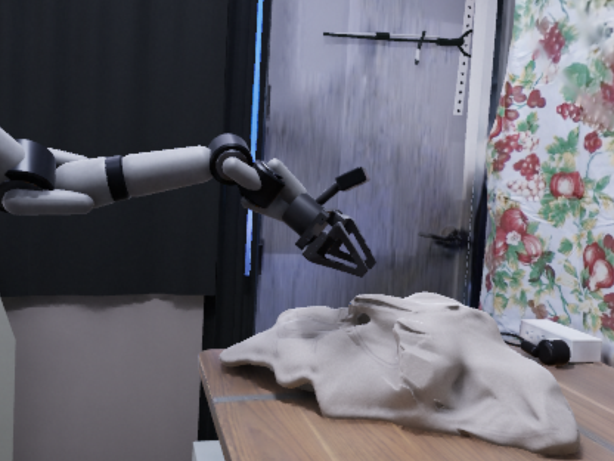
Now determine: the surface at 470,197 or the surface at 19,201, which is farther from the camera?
surface at 470,197

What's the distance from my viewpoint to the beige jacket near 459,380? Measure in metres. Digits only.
0.73

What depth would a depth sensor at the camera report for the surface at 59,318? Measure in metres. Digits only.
1.91

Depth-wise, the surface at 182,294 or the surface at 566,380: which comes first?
surface at 566,380

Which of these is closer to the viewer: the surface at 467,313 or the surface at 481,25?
surface at 467,313

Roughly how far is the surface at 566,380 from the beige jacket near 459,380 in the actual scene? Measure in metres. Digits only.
0.30

